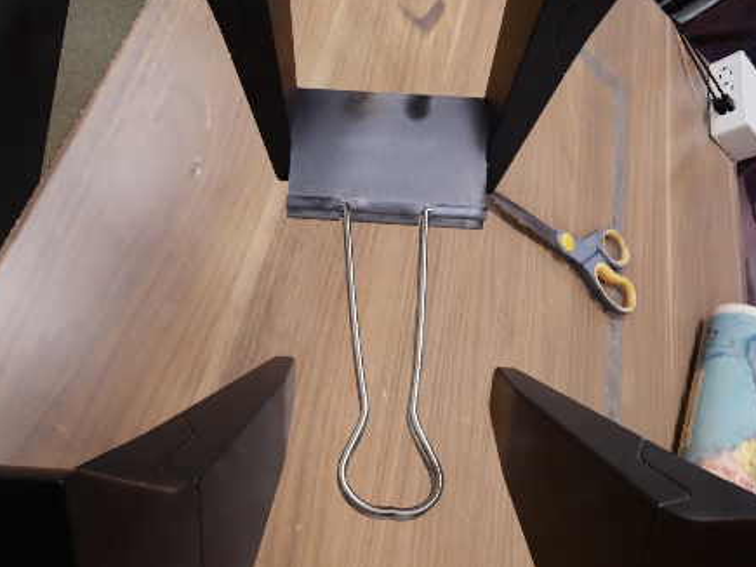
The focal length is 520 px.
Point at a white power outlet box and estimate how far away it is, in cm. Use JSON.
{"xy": [737, 134], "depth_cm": 70.6}
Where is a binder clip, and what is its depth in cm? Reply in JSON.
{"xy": [378, 133], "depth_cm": 13.4}
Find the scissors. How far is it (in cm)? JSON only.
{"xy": [586, 256], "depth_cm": 47.2}
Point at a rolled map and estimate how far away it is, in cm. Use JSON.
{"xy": [732, 331], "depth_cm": 53.4}
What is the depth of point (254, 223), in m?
0.313
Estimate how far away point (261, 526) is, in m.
0.086
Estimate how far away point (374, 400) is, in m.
0.331
